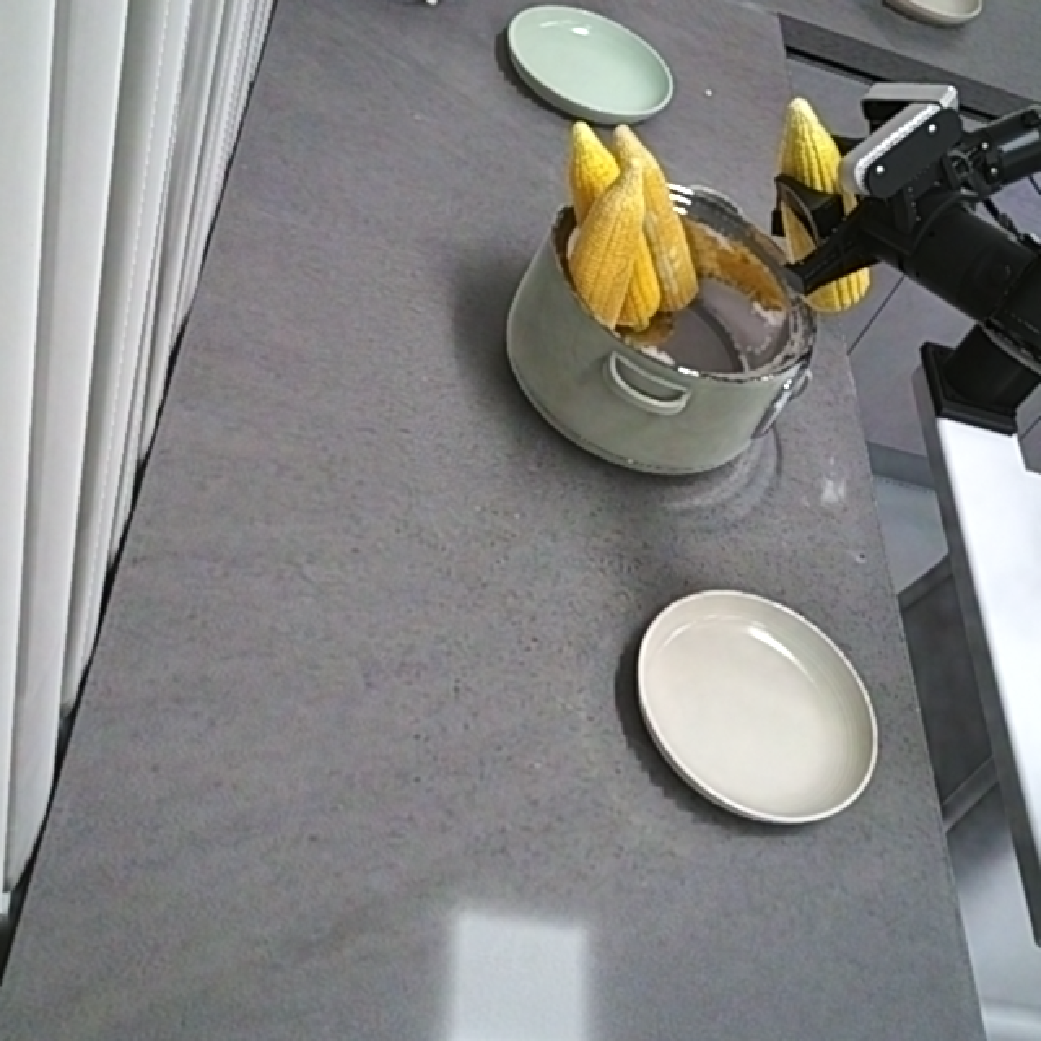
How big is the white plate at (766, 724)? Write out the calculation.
Real size: about 20.0 cm
Opposite edges: (660, 613), (850, 803)
Size in pixels = sqrt((850 - 660)^2 + (803 - 613)^2) = 269 px
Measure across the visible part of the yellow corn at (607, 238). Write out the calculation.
Real size: about 4.8 cm
Opposite edges: (580, 229), (637, 248)
Size in pixels = sqrt((637 - 580)^2 + (248 - 229)^2) = 60 px
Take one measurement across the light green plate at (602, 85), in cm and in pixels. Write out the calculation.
Real size: about 19.7 cm
Opposite edges: (509, 26), (664, 103)
Size in pixels = sqrt((664 - 509)^2 + (103 - 26)^2) = 173 px
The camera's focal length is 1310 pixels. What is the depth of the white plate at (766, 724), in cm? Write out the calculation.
Distance = focal length * real size / size in pixels = 1310 * 20.0 / 269 = 97.4 cm
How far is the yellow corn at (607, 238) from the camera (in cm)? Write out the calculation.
Distance = focal length * real size / size in pixels = 1310 * 4.8 / 60 = 104.8 cm
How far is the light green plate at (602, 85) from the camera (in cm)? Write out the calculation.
Distance = focal length * real size / size in pixels = 1310 * 19.7 / 173 = 149.2 cm
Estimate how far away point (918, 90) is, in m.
1.023
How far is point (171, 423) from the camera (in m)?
1.008
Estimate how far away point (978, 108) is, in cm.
187.2
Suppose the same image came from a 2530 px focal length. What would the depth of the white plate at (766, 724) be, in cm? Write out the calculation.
Distance = focal length * real size / size in pixels = 2530 * 20.0 / 269 = 188.1 cm
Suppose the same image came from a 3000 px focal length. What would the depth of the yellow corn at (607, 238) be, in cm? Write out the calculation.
Distance = focal length * real size / size in pixels = 3000 * 4.8 / 60 = 240.0 cm
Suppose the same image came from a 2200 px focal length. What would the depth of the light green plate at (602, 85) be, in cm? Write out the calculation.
Distance = focal length * real size / size in pixels = 2200 * 19.7 / 173 = 250.5 cm
